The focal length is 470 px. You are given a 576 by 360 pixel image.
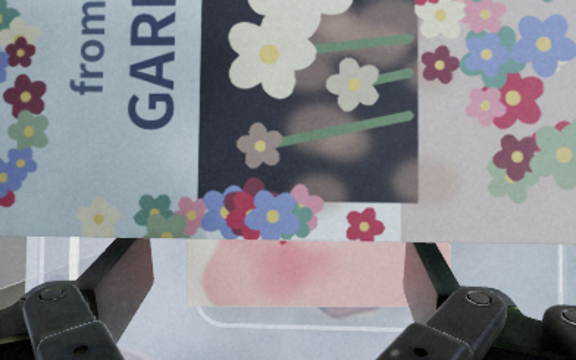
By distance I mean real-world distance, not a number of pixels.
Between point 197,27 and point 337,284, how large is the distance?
20.9 centimetres

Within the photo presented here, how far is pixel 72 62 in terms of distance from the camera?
124 mm

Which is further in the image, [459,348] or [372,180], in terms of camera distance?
[372,180]

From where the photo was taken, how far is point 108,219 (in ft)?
0.404

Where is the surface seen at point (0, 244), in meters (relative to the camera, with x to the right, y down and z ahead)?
(-0.188, 0.042, 0.312)

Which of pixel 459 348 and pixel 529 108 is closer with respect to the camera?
pixel 459 348

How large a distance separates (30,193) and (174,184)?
1.51 inches

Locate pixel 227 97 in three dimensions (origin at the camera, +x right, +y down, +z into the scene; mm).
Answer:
(-16, -21, 121)

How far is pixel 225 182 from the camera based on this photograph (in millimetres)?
121

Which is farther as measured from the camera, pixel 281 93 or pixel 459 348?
pixel 281 93

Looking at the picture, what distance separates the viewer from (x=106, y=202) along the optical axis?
123 millimetres

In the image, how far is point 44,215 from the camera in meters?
0.124

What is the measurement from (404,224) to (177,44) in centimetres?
7.5

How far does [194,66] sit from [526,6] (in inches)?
3.42

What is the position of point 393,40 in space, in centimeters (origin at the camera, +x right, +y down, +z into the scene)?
(2.7, -3.6, 11.8)

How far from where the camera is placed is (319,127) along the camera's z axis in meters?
0.119

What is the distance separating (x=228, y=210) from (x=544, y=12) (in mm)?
95

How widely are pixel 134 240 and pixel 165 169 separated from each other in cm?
3.0

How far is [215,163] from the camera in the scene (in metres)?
0.121

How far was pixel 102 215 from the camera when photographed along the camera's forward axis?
12.3cm

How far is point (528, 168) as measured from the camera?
0.115 m
